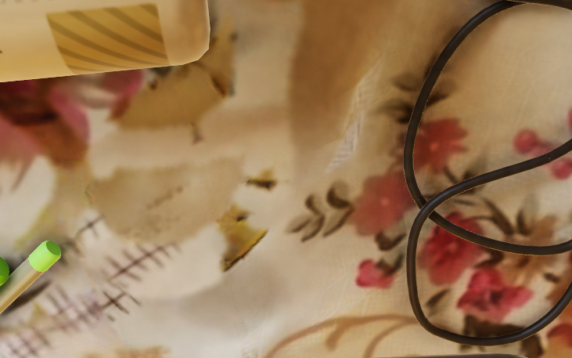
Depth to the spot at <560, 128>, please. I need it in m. Roughly 0.221 m
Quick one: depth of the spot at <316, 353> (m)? Roughly 0.243 m
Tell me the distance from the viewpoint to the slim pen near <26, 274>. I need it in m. Roughly 0.206 m
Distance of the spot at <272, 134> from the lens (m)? Roughly 0.208 m
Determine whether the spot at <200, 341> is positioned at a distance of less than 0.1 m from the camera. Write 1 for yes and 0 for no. 0
